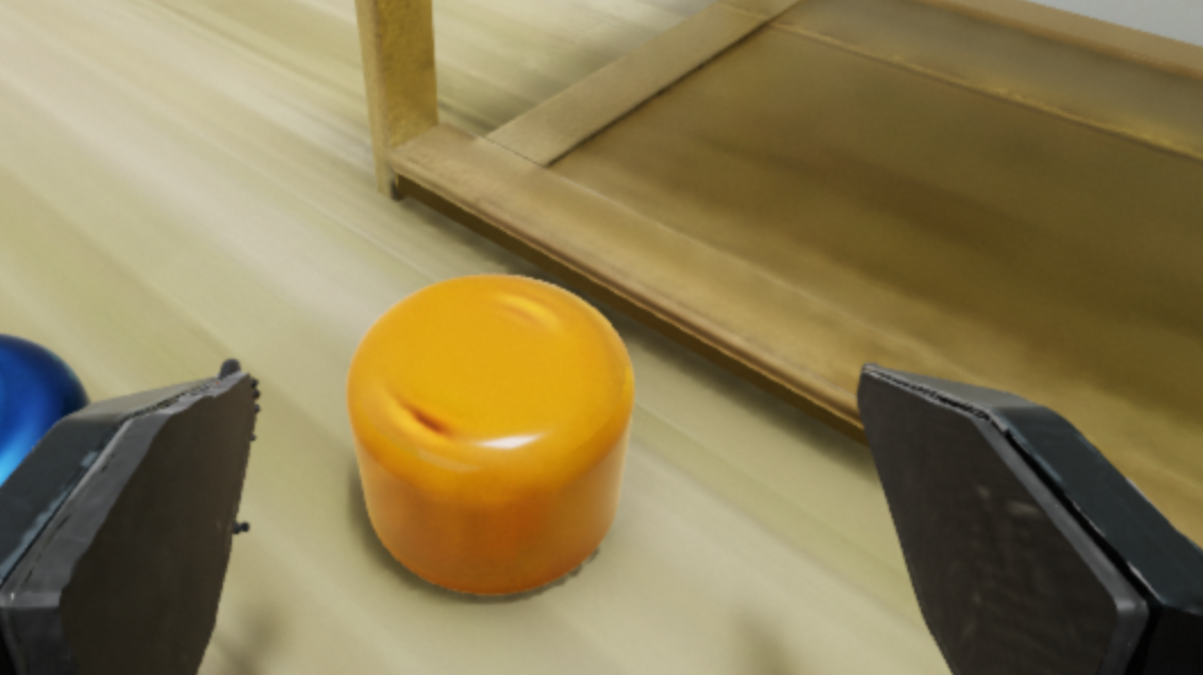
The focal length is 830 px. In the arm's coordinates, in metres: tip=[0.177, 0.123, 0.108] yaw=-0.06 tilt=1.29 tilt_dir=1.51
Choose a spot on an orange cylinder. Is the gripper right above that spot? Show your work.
Orange cylinder: pixel (426, 542)
Going straight down, the gripper lands at: (539, 600)
Offset right in the image ≈ -0.019 m
Offset up in the image ≈ 0.003 m
Image right, in the arm's axes = (cos(yaw), sin(yaw)) = (cos(-0.06), sin(-0.06)) = (0.998, -0.060)
Image up, in the arm's axes = (-sin(yaw), cos(yaw)) = (0.060, 0.998)
Move = offset right * image right + offset up * image up = -0.019 * (0.998, -0.060) + 0.003 * (0.060, 0.998) = (-0.019, 0.004) m
New position = tip + move = (0.177, 0.123) + (-0.019, 0.004) = (0.158, 0.127) m
Distance to move = sqrt((-0.019)^2 + 0.004^2) = 0.019 m
Lined up (within 0.02 m)? 0.019 < 0.02, so yes
